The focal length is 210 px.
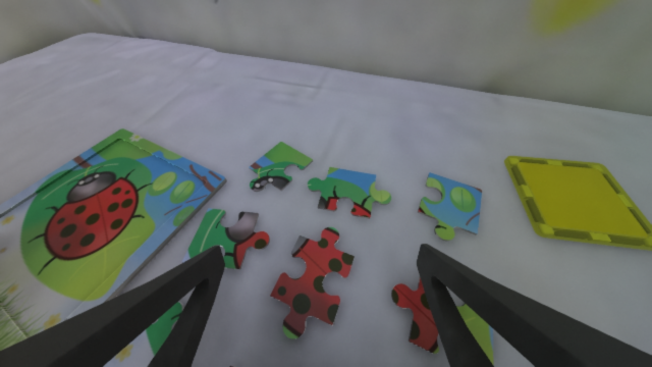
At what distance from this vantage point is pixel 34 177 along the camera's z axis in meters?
0.20

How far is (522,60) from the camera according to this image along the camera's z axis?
0.727ft

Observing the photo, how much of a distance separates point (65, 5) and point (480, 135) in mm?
688

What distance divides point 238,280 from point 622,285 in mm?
238

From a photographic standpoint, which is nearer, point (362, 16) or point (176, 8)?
point (362, 16)

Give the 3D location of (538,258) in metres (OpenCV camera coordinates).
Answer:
(0.140, 0.050, 0.140)

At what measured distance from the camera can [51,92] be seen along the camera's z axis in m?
0.28

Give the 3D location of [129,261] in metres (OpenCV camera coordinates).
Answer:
(-0.131, 0.052, 0.142)

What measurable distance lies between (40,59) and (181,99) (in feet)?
1.00

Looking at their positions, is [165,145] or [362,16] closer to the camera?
[165,145]

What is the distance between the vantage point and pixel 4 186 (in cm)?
19.0

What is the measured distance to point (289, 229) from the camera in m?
0.16

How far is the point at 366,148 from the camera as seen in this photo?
0.668 feet

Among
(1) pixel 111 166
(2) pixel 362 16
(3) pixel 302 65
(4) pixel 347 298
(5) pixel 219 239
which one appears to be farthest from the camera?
(3) pixel 302 65

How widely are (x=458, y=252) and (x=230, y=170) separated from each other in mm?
192

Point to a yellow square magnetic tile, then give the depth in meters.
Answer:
[557,203], 0.158 meters

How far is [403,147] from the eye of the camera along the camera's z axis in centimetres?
20.3

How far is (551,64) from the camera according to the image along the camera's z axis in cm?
21.8
